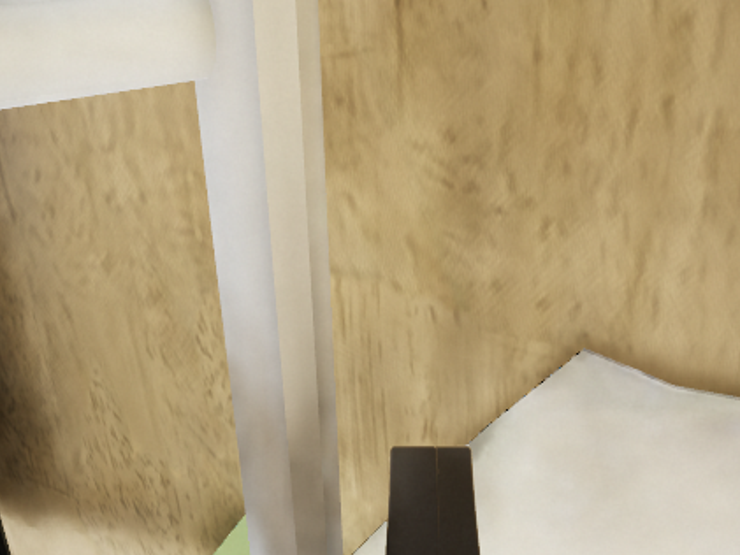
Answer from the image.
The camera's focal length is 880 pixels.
**Question:** How far ahead along the tool axis is the spot at column 524, row 178 from the TCP?
[1] 10.8 cm [2] 7.4 cm
**Answer:** [2]

**Question:** Could you tell me the side and height adjustment to line the gripper up with the spot at column 21, row 501?
[1] 14.8 cm right, 12.8 cm down [2] 14.8 cm left, 12.8 cm down [3] 14.8 cm left, 12.8 cm up [4] 14.8 cm right, 12.8 cm up
**Answer:** [2]

**Question:** Is moving up or moving down in the wrist cam view what aims the gripper at the spot at column 524, row 178?
[1] down [2] up
**Answer:** [2]

**Question:** Tell me the distance from the viewpoint to the spot at column 21, row 501.
[1] 70.3 cm [2] 14.5 cm [3] 154.7 cm [4] 32.0 cm
**Answer:** [4]

**Question:** Fingertips to the spot at column 18, row 429: how far?
[1] 4.6 cm [2] 12.9 cm [3] 7.7 cm [4] 21.7 cm
**Answer:** [4]

